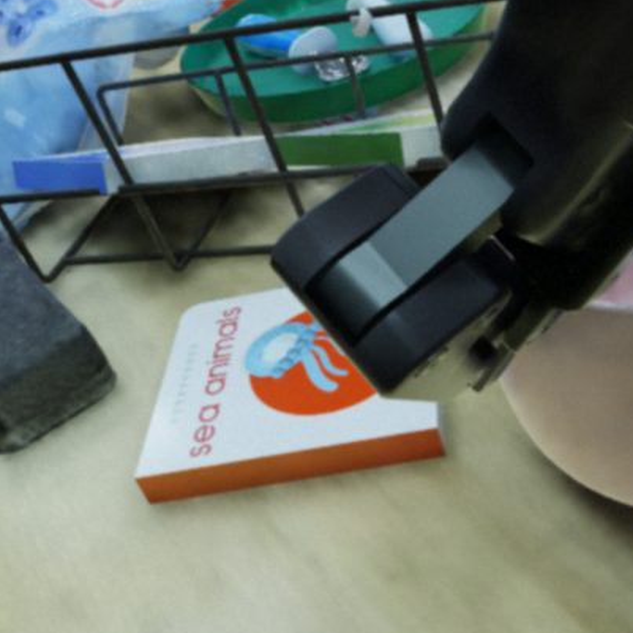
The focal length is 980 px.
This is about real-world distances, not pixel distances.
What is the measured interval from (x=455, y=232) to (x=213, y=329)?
0.825 ft

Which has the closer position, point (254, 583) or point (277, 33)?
point (254, 583)

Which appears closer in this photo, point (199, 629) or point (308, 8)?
point (199, 629)

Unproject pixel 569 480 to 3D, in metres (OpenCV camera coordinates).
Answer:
(0.075, 0.049, 0.286)

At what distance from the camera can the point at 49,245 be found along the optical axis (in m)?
0.494

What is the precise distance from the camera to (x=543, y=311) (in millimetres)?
175

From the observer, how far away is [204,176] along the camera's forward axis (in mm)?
427

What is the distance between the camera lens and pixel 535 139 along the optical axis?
0.398ft

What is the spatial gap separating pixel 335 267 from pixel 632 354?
4.01 inches

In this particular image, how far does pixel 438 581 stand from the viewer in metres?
0.273

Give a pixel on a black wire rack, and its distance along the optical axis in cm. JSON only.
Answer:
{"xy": [240, 68], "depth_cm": 35.0}

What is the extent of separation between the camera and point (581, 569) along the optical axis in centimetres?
26.2

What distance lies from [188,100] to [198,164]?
0.583 ft

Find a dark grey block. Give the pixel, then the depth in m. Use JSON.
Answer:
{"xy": [24, 384], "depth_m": 0.366}

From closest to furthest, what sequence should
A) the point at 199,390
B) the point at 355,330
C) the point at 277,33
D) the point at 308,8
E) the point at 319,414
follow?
the point at 355,330
the point at 319,414
the point at 199,390
the point at 277,33
the point at 308,8

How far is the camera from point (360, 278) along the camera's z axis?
133mm

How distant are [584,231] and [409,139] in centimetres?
21.4

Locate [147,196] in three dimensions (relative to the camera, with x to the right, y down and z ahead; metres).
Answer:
(-0.084, -0.061, 0.507)

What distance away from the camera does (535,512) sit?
281 millimetres
